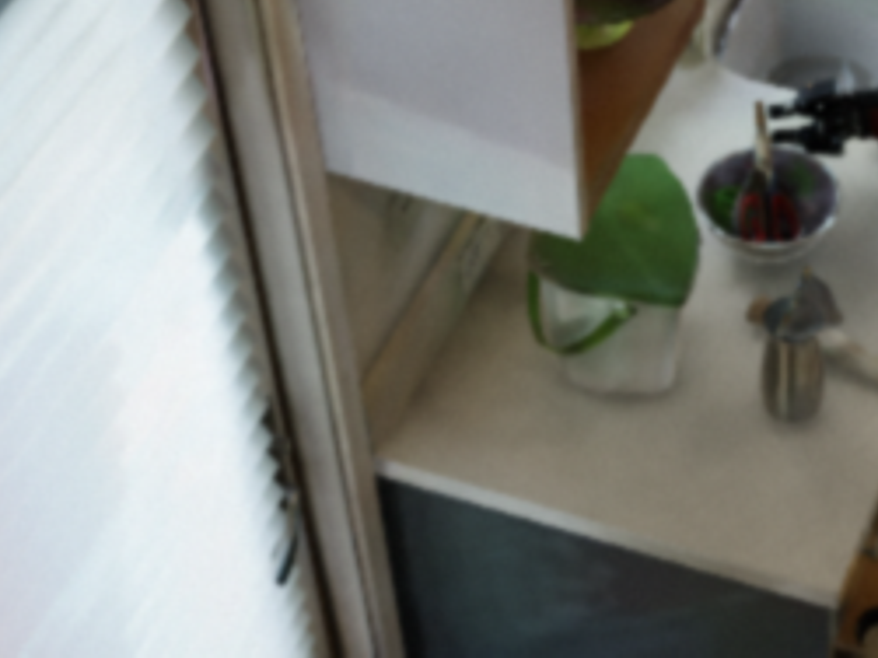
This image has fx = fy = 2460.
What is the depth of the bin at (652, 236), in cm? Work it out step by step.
True span ≈ 20.9 cm
Edges: (528, 273), (695, 273)
Apparent span = 695 - 528 = 167 px
Distance = focal length × true span / apparent span = 2460 × 20.9 / 167 = 307.9 cm
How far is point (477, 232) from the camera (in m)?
3.310
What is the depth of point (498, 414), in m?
3.200
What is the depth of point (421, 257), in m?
3.194
